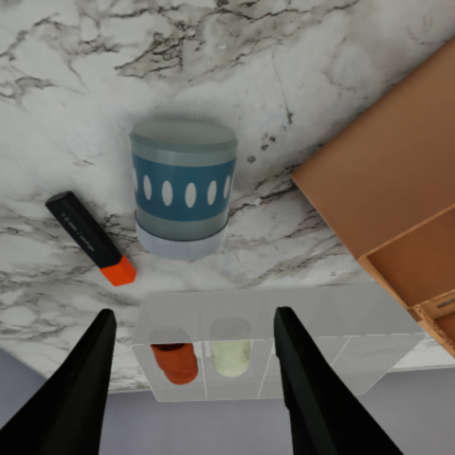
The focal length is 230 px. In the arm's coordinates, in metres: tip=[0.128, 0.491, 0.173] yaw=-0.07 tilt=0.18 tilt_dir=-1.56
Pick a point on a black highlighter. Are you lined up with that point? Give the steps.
Black highlighter: at (68, 202)
Where the gripper would land: (195, 211)
Offset right in the image: about -0.095 m
Offset up in the image: about 0.017 m
Image right, in the arm's axes = (cos(yaw), sin(yaw)) = (cos(-0.07), sin(-0.07)) = (0.998, -0.070)
Image up, in the arm's axes = (-sin(yaw), cos(yaw)) = (0.070, 0.998)
Move = offset right * image right + offset up * image up = -0.095 * (0.998, -0.070) + 0.017 * (0.070, 0.998) = (-0.094, 0.024) m
Target = tip + move = (0.128, 0.491) + (-0.094, 0.024) = (0.034, 0.515) m
Distance to move = sqrt((-0.094)^2 + 0.024^2) = 0.097 m
Lined up (within 0.02 m)? 0.097 >= 0.02, so no
